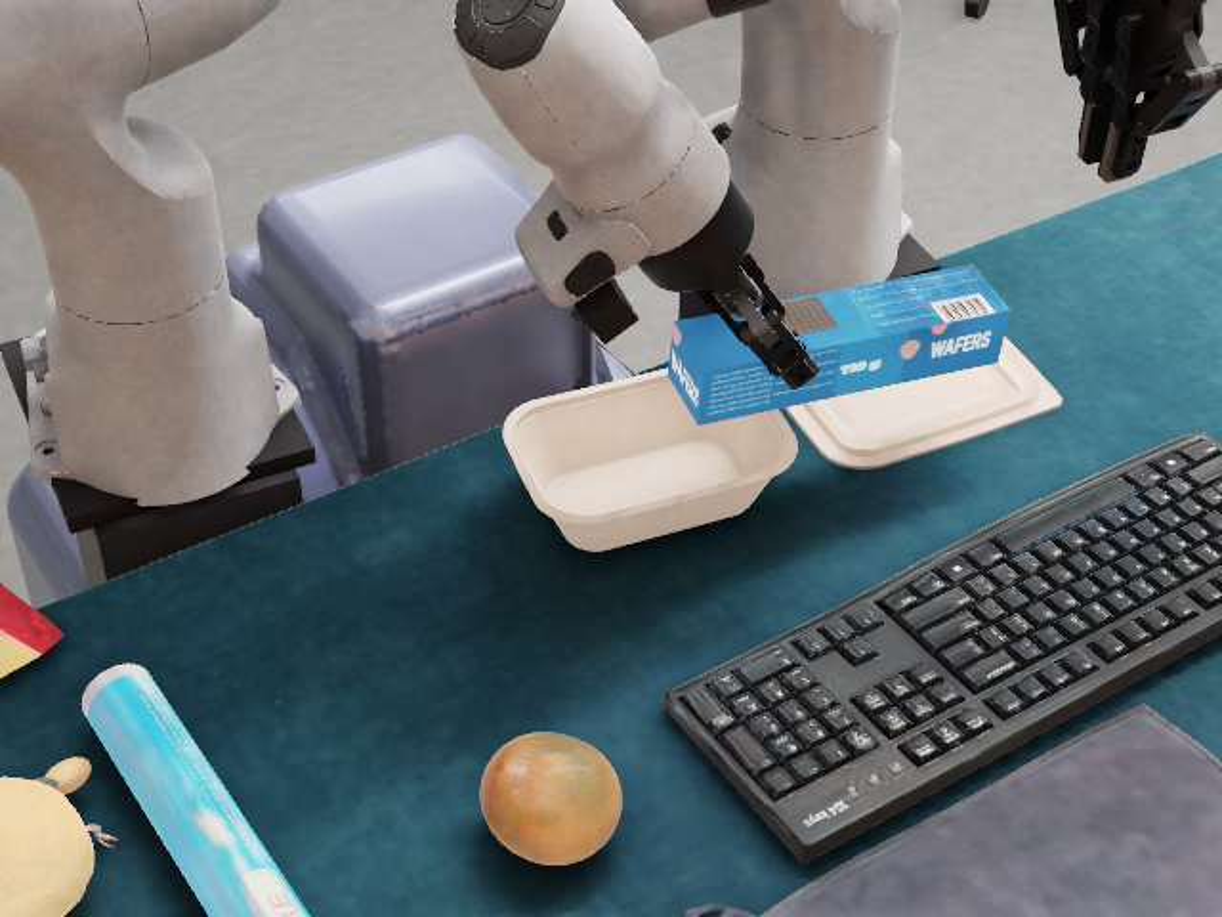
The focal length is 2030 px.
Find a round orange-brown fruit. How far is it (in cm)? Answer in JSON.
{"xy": [554, 799], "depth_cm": 109.6}
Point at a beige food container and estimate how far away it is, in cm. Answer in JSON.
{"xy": [627, 488], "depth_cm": 136.8}
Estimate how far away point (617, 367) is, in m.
2.00
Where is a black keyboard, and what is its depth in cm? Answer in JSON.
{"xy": [852, 694], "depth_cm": 120.8}
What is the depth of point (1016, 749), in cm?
120.0
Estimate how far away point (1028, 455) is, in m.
1.40
